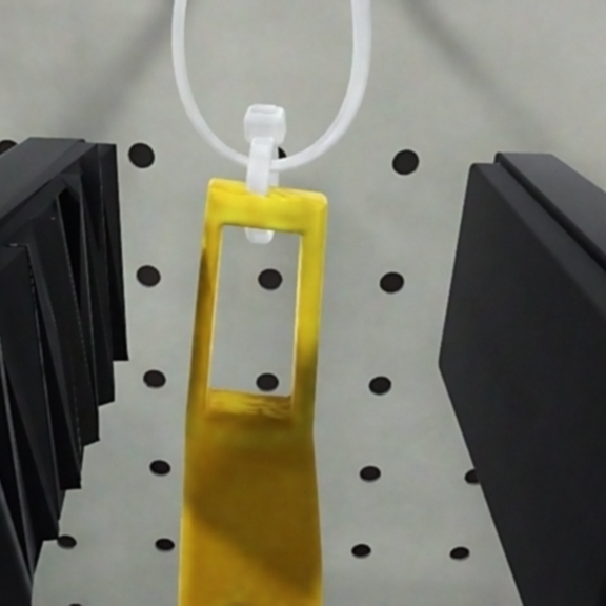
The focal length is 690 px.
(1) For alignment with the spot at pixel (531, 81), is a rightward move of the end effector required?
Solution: yes
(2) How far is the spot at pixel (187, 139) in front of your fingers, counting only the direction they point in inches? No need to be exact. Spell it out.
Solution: three inches
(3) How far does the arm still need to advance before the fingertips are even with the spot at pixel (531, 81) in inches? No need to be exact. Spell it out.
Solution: three inches
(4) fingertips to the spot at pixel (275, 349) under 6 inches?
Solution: yes
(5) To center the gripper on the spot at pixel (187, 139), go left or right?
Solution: left
